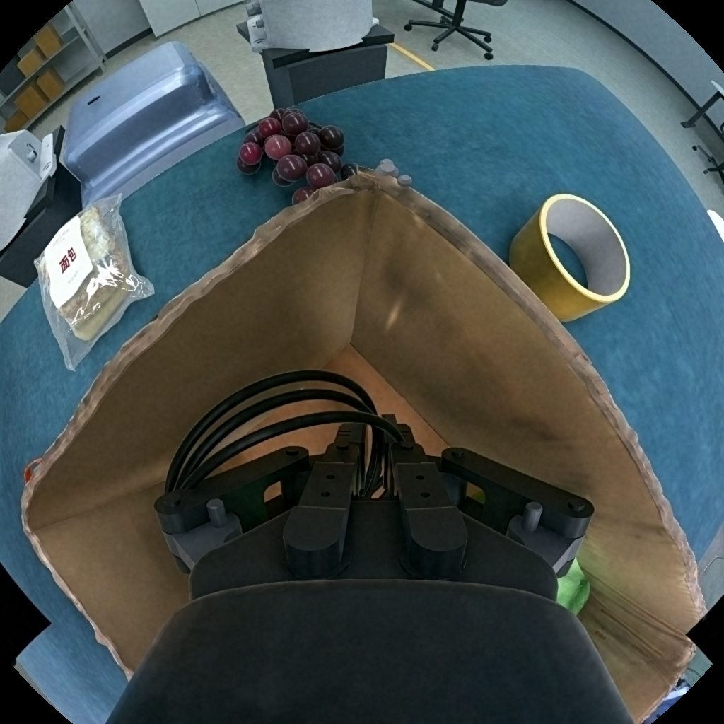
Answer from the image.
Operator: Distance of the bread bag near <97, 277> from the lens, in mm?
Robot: about 162 millimeters
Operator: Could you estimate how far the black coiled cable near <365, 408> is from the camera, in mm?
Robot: about 127 millimeters
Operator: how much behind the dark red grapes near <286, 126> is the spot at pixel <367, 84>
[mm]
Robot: about 74 millimeters
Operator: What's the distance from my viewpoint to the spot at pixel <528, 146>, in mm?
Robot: about 247 millimeters
